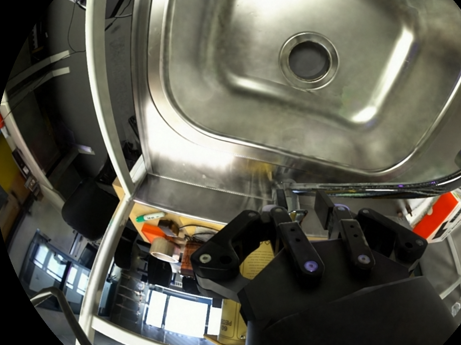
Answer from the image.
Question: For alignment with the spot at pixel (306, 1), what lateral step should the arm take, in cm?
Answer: right 3.9 cm

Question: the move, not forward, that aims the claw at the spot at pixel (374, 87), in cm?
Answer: right 20.4 cm; up 15.8 cm

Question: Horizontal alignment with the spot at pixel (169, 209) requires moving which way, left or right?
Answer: left

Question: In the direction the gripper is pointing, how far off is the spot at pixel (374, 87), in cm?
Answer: 19.5 cm

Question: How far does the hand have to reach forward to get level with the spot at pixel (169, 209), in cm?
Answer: 7.8 cm

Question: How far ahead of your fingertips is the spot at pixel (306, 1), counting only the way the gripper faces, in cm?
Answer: 12.4 cm

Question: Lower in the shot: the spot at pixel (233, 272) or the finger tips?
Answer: the spot at pixel (233, 272)

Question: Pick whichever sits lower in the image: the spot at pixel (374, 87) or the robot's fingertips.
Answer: the robot's fingertips

